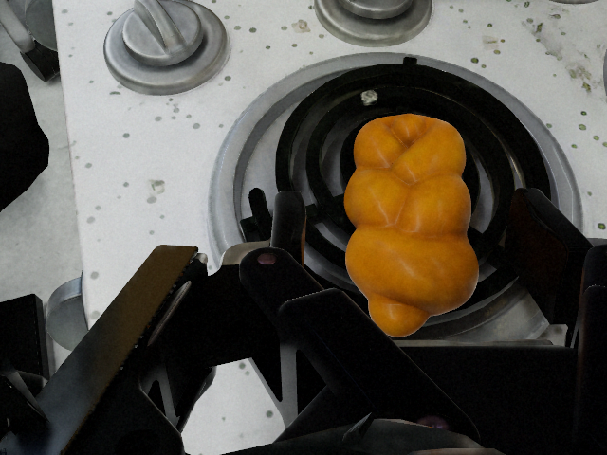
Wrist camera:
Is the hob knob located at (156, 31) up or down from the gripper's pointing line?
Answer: up
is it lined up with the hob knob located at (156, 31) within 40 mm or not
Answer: Nope.
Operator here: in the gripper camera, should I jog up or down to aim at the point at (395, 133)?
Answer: up
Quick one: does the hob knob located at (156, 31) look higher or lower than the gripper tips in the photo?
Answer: Higher.
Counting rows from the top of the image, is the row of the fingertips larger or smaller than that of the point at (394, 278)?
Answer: Smaller.
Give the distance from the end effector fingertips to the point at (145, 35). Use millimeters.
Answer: 139
